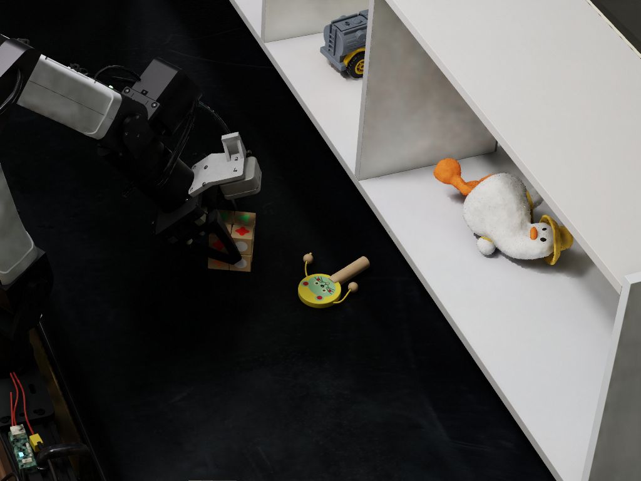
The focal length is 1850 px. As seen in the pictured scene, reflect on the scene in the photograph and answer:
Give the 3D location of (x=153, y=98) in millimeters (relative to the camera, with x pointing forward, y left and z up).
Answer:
(2017, 182, 155)

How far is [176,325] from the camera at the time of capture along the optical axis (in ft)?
6.916

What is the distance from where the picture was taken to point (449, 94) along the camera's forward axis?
215.8cm

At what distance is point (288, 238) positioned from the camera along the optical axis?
7.346 ft

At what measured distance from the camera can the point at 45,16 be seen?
258.8 centimetres

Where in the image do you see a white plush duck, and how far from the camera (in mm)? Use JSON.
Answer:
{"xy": [506, 210], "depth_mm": 2070}

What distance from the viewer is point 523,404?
6.266 feet

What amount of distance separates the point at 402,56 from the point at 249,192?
0.777ft

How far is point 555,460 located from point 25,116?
0.914 m

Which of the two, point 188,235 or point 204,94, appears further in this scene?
point 204,94

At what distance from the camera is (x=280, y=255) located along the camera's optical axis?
87.18 inches

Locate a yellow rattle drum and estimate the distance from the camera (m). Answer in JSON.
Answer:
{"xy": [312, 292], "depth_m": 2.151}

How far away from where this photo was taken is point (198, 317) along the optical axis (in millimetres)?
2121

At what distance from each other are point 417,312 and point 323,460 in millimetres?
266

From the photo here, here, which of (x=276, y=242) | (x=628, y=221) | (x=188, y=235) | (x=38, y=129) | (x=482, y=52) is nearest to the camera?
(x=628, y=221)

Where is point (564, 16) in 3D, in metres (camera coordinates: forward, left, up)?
(1.972, -0.260, 0.239)

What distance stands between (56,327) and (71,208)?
0.704 ft

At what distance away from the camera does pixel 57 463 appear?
6.336ft
